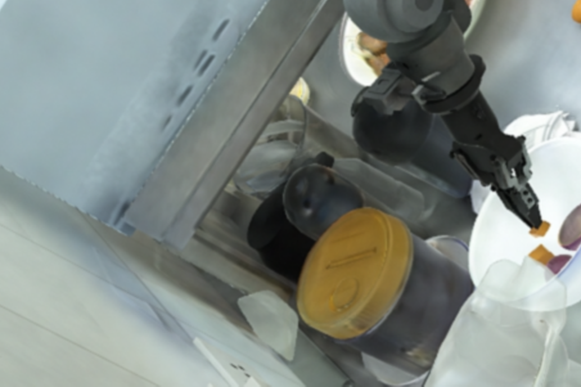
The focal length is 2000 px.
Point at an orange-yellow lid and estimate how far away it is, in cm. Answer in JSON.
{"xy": [337, 264], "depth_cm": 209.3}
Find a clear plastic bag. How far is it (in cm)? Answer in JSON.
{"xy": [473, 358], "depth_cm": 199.9}
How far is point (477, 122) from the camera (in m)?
2.01
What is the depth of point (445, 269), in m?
2.09
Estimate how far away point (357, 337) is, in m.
2.05
